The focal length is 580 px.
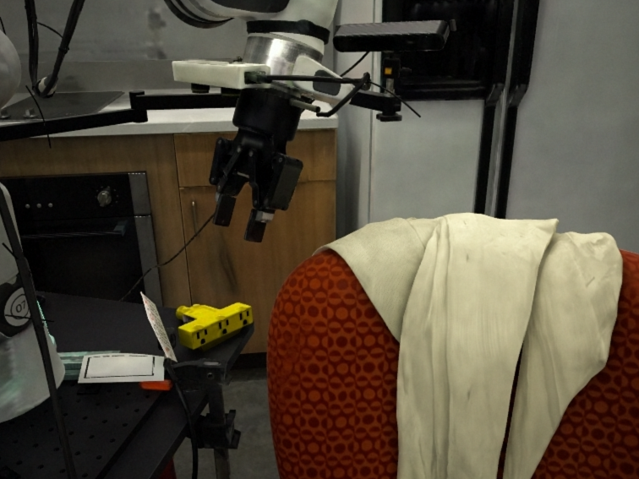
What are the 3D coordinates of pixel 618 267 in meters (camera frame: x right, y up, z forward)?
(0.294, -0.027, 0.573)

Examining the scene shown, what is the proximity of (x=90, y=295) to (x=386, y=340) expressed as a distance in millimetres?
1344

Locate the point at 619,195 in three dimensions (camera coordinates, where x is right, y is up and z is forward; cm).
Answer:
(83.2, 12.2, 161.3)

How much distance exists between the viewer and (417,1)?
55.93 inches

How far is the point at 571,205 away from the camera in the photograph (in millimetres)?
1610

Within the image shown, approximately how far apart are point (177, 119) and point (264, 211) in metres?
1.052

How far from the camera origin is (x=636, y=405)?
0.574 meters

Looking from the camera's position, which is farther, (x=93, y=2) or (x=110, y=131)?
(x=93, y=2)

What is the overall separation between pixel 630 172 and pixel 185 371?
4.554ft

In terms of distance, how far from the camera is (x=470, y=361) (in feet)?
1.891

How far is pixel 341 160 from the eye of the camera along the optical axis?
81.23 inches

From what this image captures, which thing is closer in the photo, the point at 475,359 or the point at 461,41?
the point at 475,359

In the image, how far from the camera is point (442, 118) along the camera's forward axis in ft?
4.864

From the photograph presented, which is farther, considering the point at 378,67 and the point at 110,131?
the point at 110,131

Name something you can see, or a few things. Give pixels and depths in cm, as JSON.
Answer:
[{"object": "black cord", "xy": [193, 432], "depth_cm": 66.8}, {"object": "yellow power outlet", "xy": [204, 334], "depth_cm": 79.0}, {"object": "white cloth", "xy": [430, 273], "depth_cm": 59.4}]

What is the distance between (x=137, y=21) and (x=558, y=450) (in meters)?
1.949

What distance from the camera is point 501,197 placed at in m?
1.571

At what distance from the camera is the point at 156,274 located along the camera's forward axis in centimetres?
172.8
